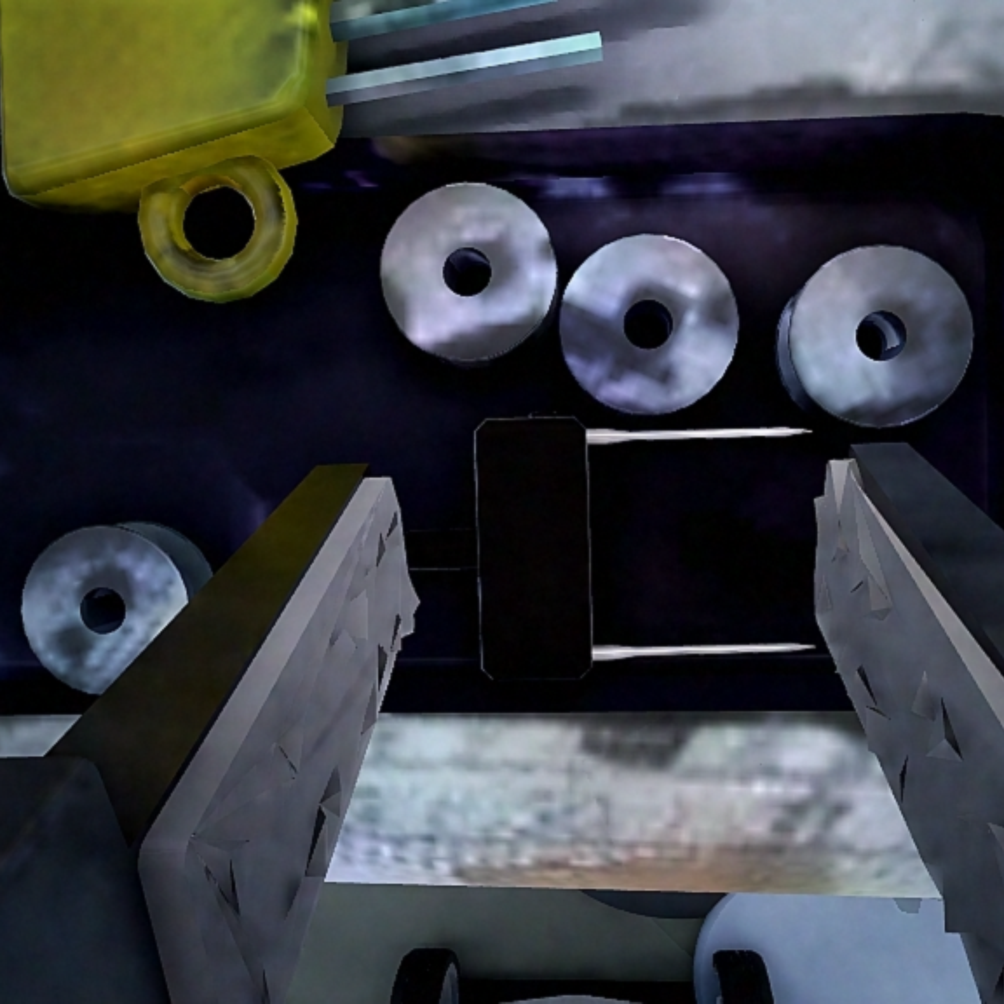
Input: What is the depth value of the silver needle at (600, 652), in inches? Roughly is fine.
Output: 4 inches
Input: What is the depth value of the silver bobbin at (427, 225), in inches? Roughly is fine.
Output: 4 inches
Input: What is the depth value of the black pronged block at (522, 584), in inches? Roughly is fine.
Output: 4 inches
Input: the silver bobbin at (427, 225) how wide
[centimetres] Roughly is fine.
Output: 2 centimetres
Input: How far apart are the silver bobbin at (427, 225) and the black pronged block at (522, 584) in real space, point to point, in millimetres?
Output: 46 millimetres
